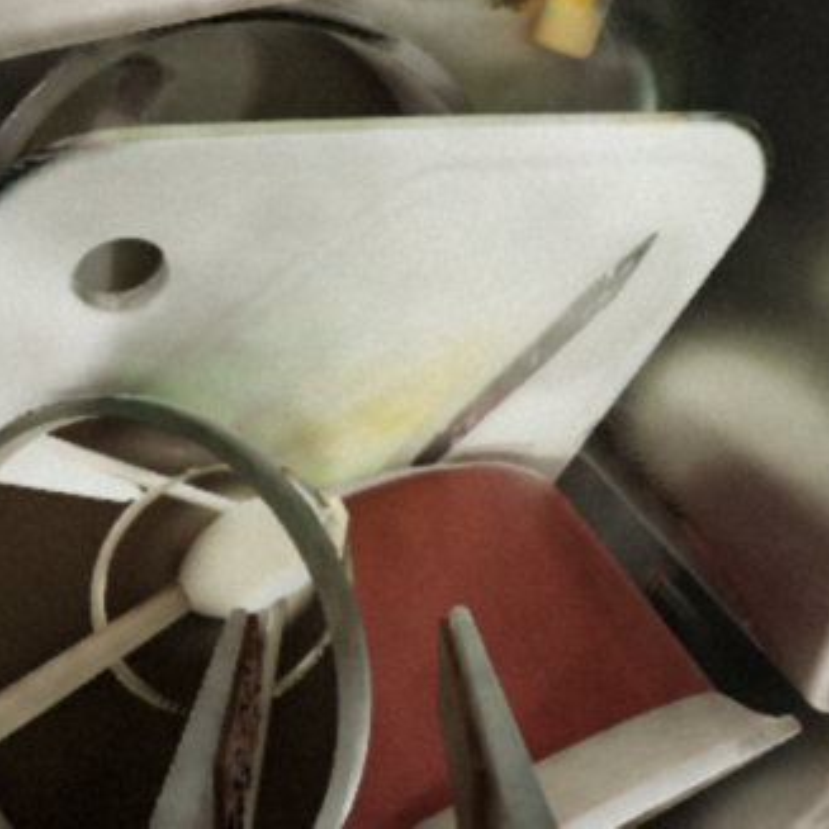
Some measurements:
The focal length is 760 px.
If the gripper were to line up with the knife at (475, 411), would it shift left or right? right
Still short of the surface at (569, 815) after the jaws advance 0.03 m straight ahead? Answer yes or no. no
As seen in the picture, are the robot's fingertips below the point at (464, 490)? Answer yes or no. yes
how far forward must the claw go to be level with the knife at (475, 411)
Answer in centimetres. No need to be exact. 11 cm
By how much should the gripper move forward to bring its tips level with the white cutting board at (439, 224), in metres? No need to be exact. 0.04 m
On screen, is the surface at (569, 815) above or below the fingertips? below
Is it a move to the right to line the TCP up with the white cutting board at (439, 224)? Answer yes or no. yes
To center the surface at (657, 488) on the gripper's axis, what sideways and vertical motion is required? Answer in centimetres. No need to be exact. 14 cm right / 2 cm down
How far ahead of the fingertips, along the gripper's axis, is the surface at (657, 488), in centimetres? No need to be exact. 17 cm
